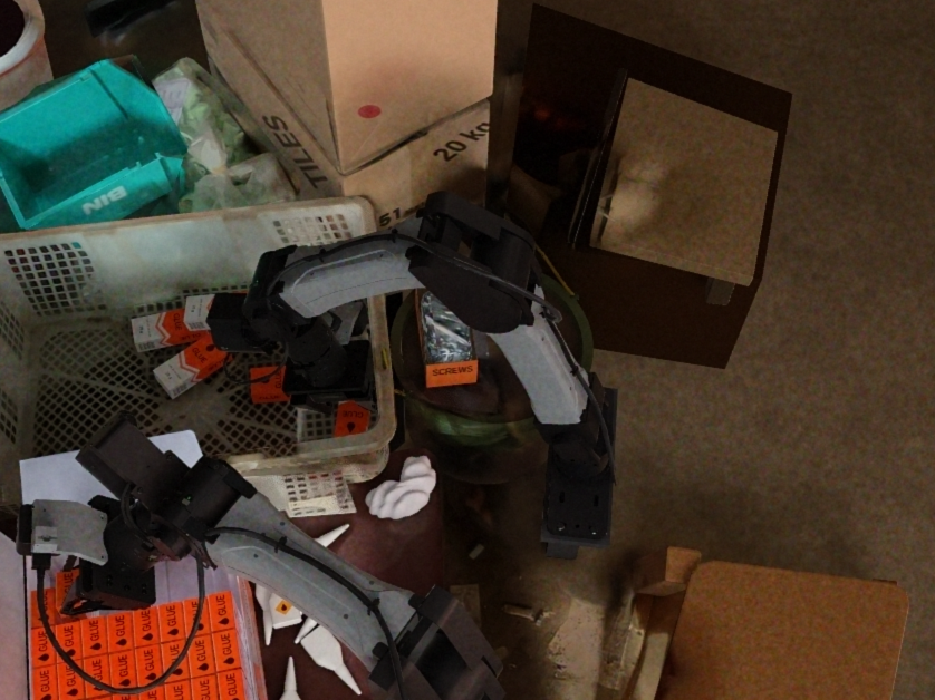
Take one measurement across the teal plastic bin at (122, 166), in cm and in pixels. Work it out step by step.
Actual size ≈ 23.0 cm
Opposite edges: (5, 196), (167, 109)
Apparent size = sqrt((167 - 5)^2 + (196 - 109)^2) = 184 px
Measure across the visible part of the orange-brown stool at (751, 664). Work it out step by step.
Actual size ≈ 34.9 cm
Opposite edges: (625, 645), (893, 687)
Apparent size = sqrt((893 - 625)^2 + (687 - 645)^2) = 271 px
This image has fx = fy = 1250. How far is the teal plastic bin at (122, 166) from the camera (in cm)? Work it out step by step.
Distance = focal length * actual size / apparent size = 1250 * 23.0 / 184 = 156.2 cm
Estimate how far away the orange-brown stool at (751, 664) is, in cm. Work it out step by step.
Distance = focal length * actual size / apparent size = 1250 * 34.9 / 271 = 161.0 cm
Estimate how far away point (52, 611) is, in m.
1.21
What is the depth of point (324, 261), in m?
1.25
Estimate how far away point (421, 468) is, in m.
1.49
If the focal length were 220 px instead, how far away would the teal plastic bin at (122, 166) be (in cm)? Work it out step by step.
Distance = focal length * actual size / apparent size = 220 * 23.0 / 184 = 27.5 cm
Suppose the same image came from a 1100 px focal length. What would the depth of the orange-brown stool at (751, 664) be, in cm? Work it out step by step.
Distance = focal length * actual size / apparent size = 1100 * 34.9 / 271 = 141.7 cm
